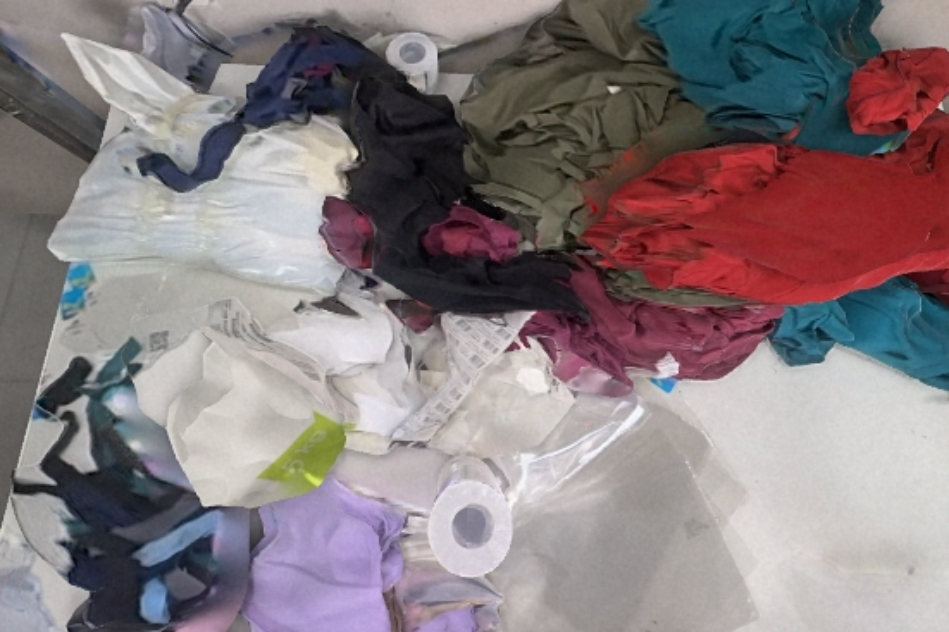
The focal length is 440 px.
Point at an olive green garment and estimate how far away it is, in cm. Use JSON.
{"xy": [579, 136], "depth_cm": 62.8}
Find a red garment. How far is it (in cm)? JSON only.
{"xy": [791, 229], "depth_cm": 51.8}
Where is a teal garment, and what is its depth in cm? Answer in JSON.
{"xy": [922, 336], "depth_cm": 63.6}
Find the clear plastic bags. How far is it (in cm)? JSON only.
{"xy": [607, 488], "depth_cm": 61.6}
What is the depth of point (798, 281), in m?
0.525
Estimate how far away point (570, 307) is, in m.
0.625
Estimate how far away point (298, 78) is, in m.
0.657
